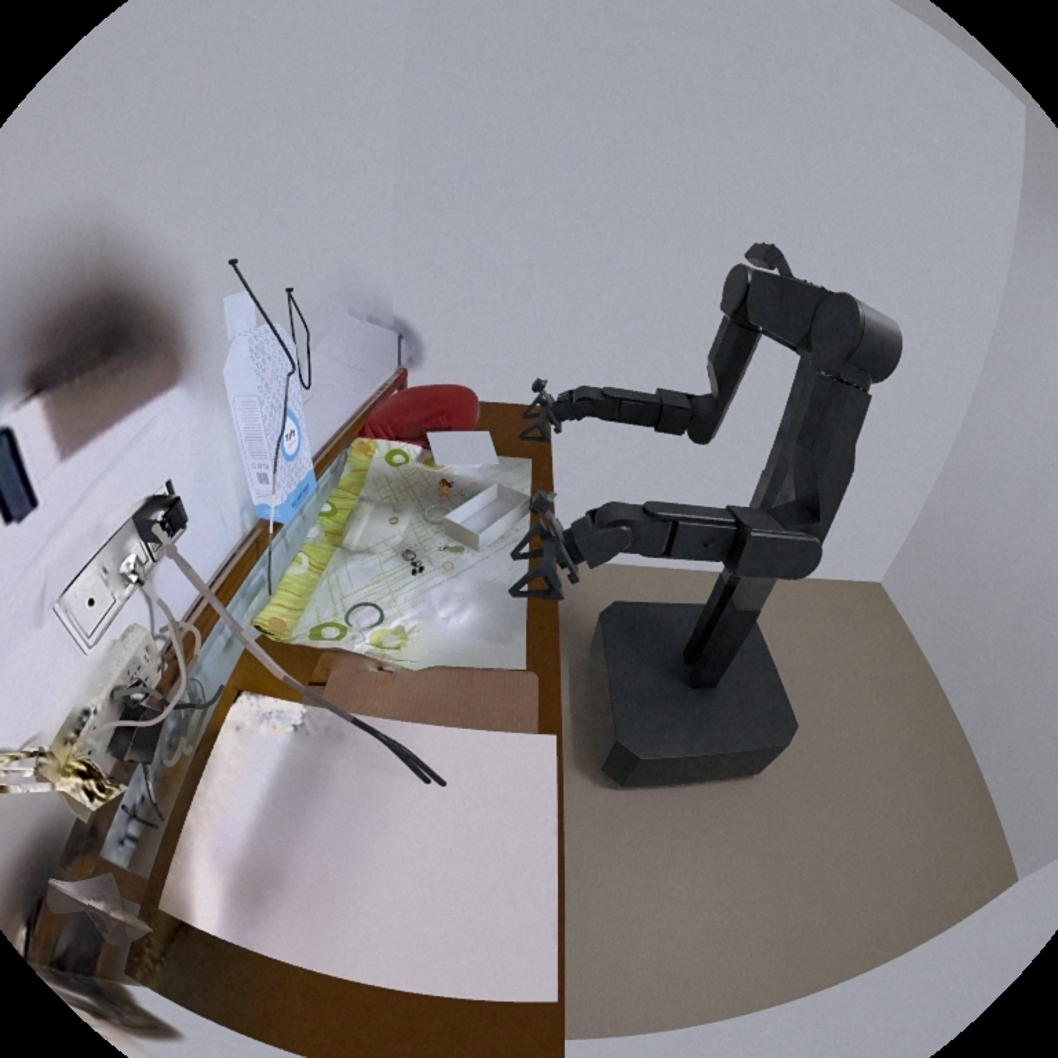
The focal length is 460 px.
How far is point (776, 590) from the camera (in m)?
2.032
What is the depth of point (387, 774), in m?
0.425
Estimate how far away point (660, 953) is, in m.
0.807
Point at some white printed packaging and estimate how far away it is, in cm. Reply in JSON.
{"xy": [262, 423], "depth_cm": 67.1}
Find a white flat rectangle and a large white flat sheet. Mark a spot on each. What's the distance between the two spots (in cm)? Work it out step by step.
White flat rectangle: at (444, 452), depth ≈ 120.5 cm
Large white flat sheet: at (357, 885), depth ≈ 32.1 cm
Gap in the image plane ≈ 54.9 cm
Depth gap = 120.5 - 32.1 = 88.4 cm
Distance = sqrt(gap in the image plane^2 + depth gap^2) = sqrt(54.9^2 + 88.4^2) = 104.1 cm
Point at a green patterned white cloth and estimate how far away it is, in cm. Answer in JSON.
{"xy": [346, 550], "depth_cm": 91.3}
